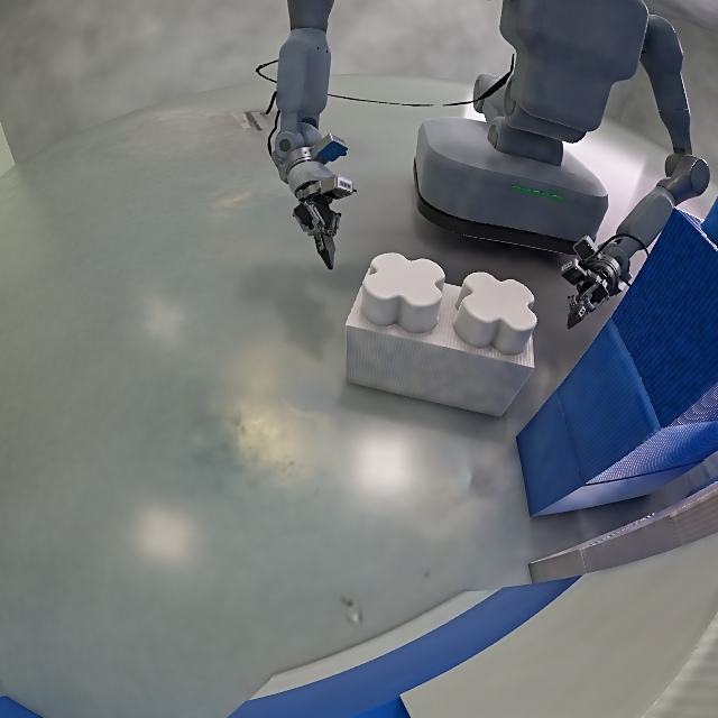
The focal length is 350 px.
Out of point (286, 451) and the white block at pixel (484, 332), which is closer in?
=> The white block at pixel (484, 332), I think.
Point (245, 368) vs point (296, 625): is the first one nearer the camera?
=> no
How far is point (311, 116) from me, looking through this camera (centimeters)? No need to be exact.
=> Maybe 57 centimetres.
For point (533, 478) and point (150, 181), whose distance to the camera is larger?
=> point (150, 181)
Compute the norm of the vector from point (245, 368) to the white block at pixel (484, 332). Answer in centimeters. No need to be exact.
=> I get 44 centimetres.
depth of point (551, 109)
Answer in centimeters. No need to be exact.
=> It's about 53 centimetres away.
